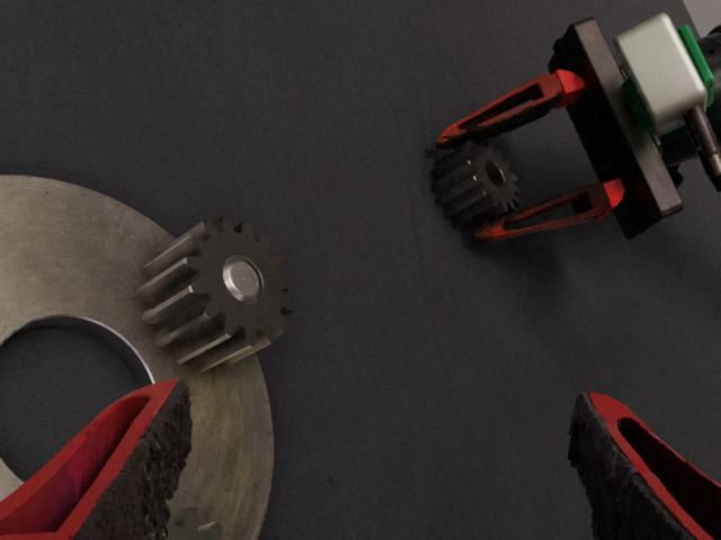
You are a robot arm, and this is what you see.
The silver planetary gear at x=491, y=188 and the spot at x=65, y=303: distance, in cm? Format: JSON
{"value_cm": 23.4}
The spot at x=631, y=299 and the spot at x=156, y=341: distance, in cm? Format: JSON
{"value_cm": 39.2}
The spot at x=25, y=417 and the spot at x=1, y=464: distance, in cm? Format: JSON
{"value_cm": 1.9}
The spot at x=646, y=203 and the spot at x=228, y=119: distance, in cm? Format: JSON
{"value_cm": 20.7}
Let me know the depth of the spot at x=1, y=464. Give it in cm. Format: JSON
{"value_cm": 20.1}
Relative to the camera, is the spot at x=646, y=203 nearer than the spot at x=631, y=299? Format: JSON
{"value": true}
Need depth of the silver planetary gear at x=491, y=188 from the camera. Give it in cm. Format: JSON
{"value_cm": 40.6}
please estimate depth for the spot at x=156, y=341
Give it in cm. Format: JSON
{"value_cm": 24.7}
